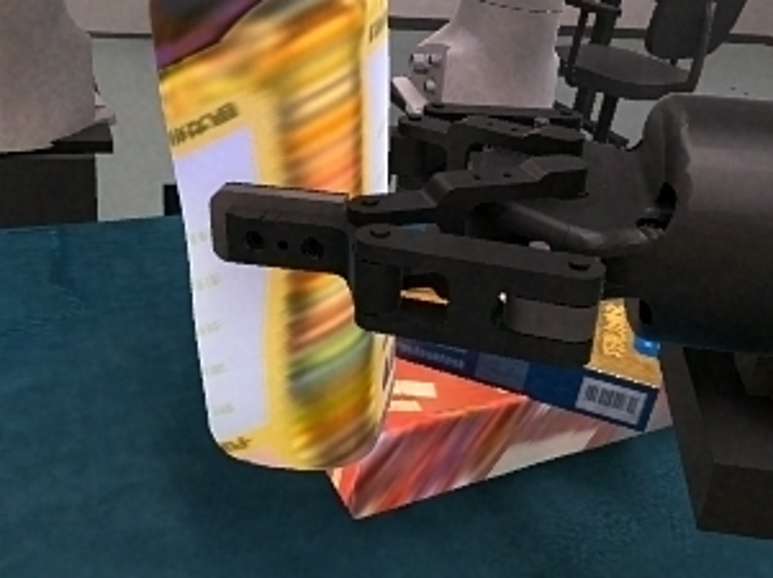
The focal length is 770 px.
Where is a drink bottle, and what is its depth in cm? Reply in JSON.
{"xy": [312, 104], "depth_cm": 20.3}
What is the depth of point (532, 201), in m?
0.21
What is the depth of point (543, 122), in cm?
27.8
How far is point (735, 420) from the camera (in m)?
0.23
